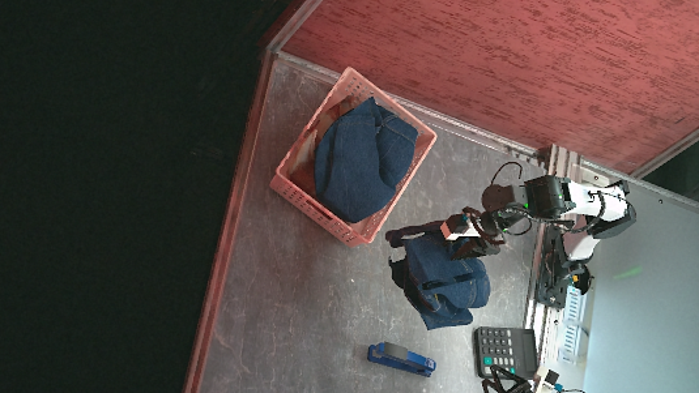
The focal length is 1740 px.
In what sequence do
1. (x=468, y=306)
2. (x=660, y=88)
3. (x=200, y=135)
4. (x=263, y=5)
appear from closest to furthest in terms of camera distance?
(x=468, y=306) → (x=660, y=88) → (x=263, y=5) → (x=200, y=135)

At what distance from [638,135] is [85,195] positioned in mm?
1417

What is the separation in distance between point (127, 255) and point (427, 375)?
1.021m

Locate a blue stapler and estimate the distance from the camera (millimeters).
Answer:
(420, 362), 3771 millimeters

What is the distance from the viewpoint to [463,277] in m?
3.617

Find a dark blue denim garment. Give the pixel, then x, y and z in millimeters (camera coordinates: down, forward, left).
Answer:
[429,287], at (184, 3517, -161)

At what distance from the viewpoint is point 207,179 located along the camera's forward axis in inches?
182.56

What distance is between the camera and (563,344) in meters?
3.989

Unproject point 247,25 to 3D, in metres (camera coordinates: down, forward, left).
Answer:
(-0.415, 4.228, 0.247)

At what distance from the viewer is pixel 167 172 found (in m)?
4.596

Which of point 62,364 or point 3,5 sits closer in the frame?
point 62,364

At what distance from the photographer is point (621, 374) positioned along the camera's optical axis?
13.204 ft

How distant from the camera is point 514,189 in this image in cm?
342.1

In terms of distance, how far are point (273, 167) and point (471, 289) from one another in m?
0.563

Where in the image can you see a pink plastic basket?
[350, 234]

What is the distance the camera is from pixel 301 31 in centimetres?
394.4

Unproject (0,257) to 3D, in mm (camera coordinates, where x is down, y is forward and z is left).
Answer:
(152, 4324, 862)

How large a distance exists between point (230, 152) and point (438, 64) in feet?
3.034

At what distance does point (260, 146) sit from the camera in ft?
12.634

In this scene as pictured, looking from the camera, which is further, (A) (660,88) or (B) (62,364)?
(B) (62,364)
